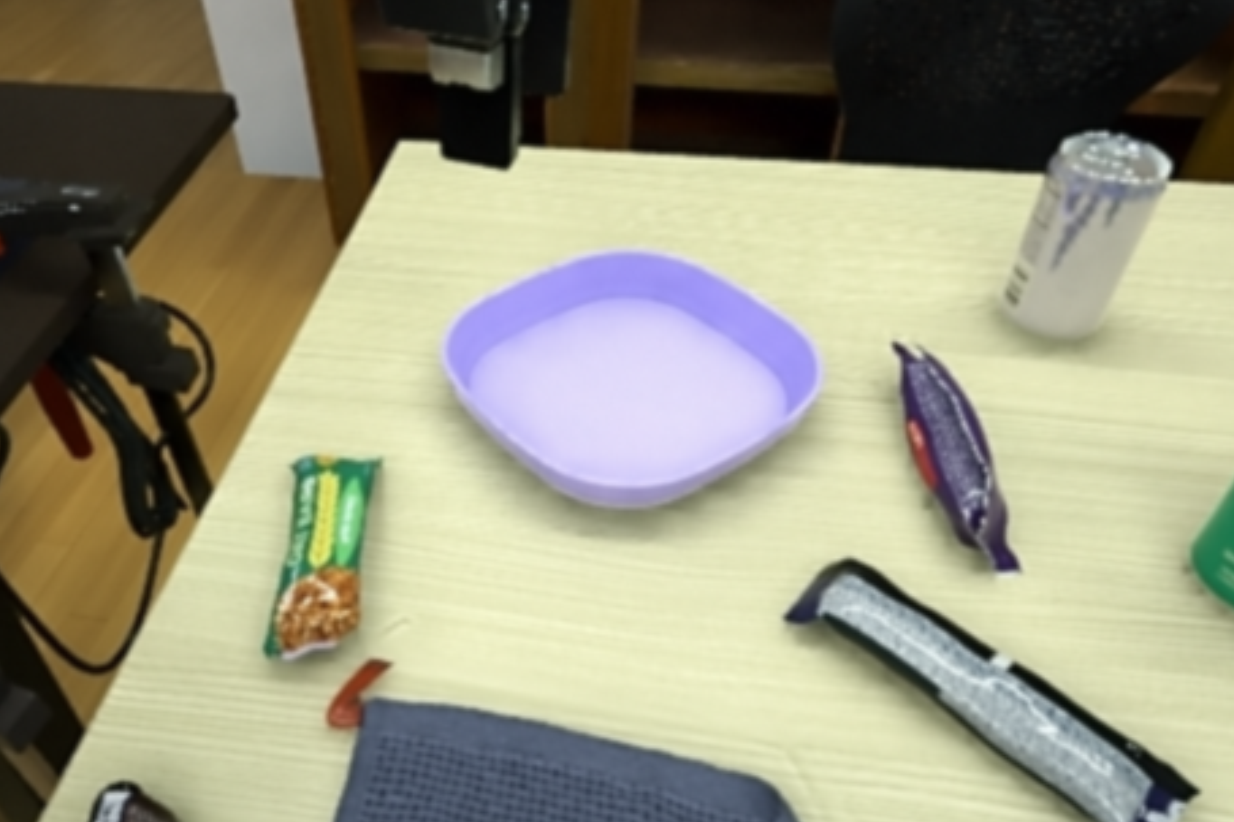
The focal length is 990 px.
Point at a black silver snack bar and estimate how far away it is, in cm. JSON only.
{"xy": [1031, 736], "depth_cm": 37.6}
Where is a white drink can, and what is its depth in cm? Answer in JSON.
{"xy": [1097, 185], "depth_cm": 51.4}
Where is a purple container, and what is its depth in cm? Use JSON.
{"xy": [603, 337], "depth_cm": 58.7}
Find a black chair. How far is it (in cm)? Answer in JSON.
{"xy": [961, 126], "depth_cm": 124.0}
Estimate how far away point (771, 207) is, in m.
0.701
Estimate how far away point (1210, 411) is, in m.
0.533
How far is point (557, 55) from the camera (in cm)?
29.7
